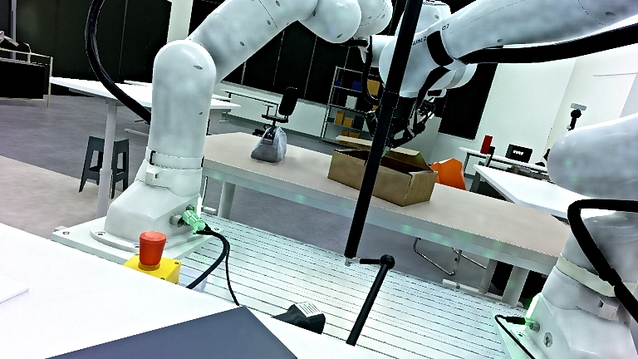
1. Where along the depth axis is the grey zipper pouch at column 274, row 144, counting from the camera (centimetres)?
109.1 cm.
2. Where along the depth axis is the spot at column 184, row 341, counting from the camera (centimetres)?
35.1 cm.
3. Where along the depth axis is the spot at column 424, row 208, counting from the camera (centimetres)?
99.0 cm.
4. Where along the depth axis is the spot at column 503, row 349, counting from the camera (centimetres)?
67.1 cm.
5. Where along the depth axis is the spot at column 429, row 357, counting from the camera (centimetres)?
60.0 cm.
